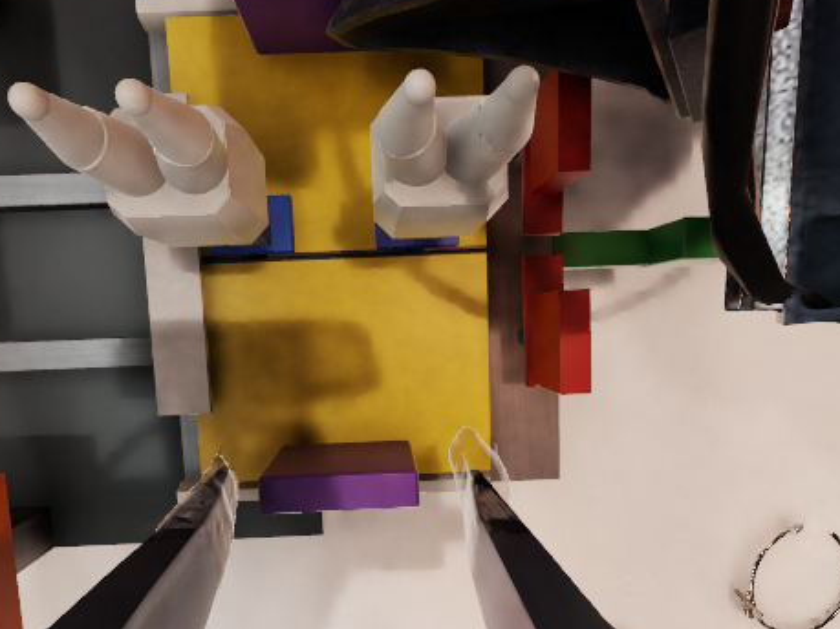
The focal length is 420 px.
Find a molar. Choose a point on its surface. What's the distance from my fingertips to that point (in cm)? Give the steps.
Where the fingertips would meet: at (347, 473), depth ≈ 10.8 cm
Molar: at (432, 150), depth ≈ 6.4 cm
Ahead = object depth - fingertip depth = 6.4 - 10.8 = -4.4 cm
Right of the fingertips ≈ 1.6 cm
Down from the fingertips ≈ -6.1 cm
Distance = sqrt(ahead^2 + right^2 + down^2) = sqrt((-4.4)^2 + 1.6^2 + (-6.1)^2) = 7.7 cm
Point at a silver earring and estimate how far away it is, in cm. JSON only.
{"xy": [751, 606], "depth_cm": 18.6}
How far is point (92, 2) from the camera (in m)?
0.138
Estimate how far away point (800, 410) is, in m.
0.189
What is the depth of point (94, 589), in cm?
7.0
